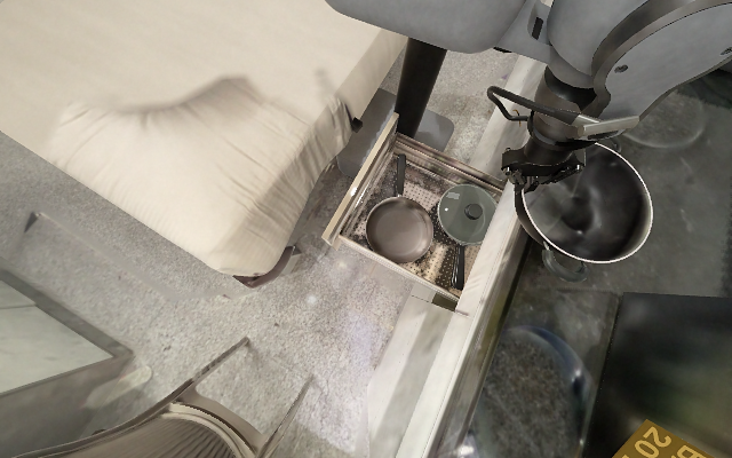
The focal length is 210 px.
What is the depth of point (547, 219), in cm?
42.5
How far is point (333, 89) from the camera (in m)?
0.730
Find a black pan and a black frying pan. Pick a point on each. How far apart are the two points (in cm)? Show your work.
Black pan: pixel (606, 219), depth ≈ 41.2 cm
Black frying pan: pixel (460, 277), depth ≈ 67.4 cm
Offset in the image plane ≈ 23.9 cm
Depth offset = 67.4 − 41.2 = 26.2 cm
Straight-line distance = √(offset in the image plane² + depth offset²) = √(23.9² + 26.2²) = 35.5 cm
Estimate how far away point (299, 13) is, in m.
0.802
